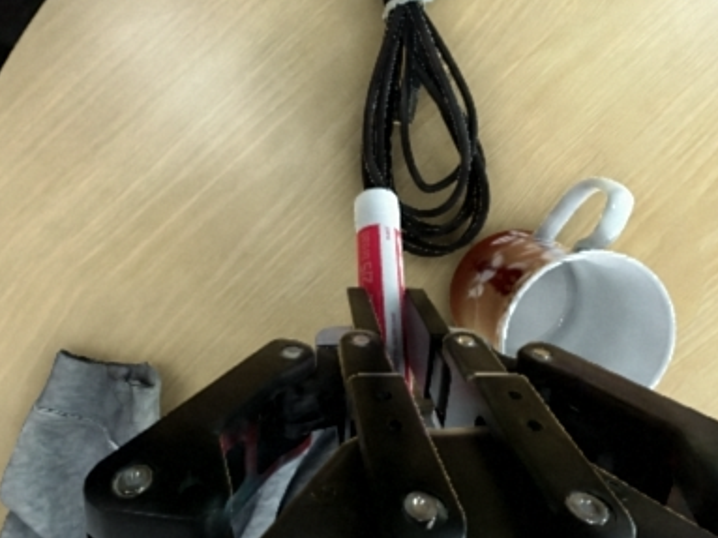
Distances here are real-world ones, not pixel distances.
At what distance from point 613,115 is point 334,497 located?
1.076 feet

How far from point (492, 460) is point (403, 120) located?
0.706ft

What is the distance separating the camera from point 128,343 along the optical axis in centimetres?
31.6

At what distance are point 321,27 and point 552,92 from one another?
0.524 ft

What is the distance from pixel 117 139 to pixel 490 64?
0.251 m

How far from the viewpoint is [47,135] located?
0.922 feet

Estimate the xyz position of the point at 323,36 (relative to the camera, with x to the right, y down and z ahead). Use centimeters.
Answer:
(-2.5, -15.2, 28.5)

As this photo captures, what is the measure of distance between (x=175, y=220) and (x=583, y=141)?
11.16 inches

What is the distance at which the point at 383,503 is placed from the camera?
71 millimetres

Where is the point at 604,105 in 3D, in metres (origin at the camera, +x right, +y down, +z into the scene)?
(0.164, -0.113, 0.313)

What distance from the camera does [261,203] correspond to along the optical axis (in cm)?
30.4

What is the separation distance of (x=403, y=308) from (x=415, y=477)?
0.311 feet

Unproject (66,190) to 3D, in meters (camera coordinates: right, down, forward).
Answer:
(-0.196, -0.054, 0.289)

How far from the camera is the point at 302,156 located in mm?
300

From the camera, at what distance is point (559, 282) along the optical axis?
33.0 cm

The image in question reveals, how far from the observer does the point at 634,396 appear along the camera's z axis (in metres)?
0.110

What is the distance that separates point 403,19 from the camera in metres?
0.263

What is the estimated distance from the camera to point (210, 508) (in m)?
0.072
